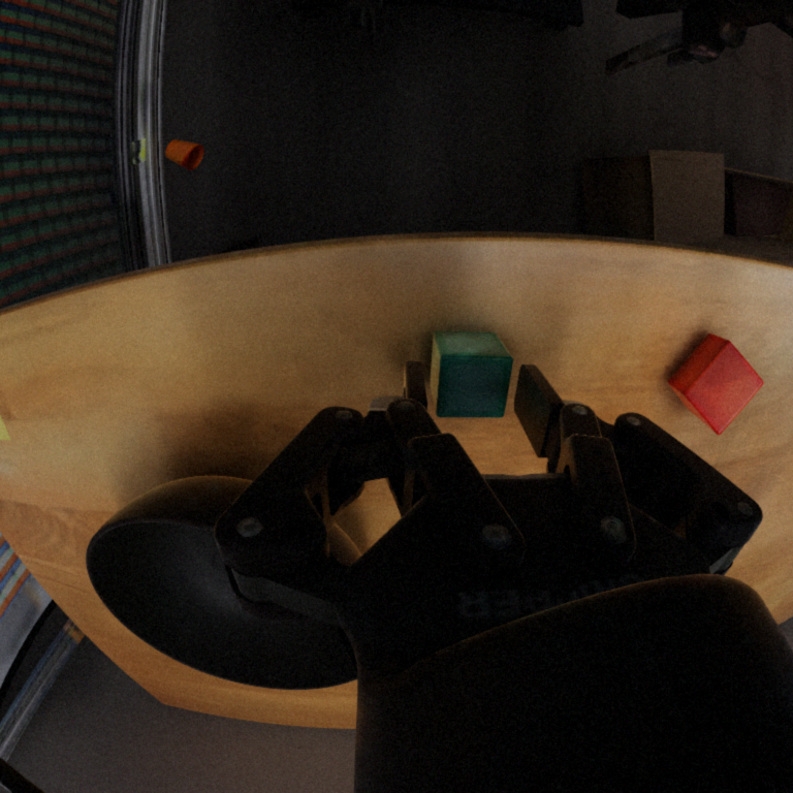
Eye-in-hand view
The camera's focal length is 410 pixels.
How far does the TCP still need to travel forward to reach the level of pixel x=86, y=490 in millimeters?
Pixel x=86, y=490: 17 millimetres.
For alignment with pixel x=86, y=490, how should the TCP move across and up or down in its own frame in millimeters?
The move is 246 millimetres to the left and 90 millimetres down.
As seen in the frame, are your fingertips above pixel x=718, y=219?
No.
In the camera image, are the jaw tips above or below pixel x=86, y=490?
The jaw tips appear above pixel x=86, y=490 in the camera image.
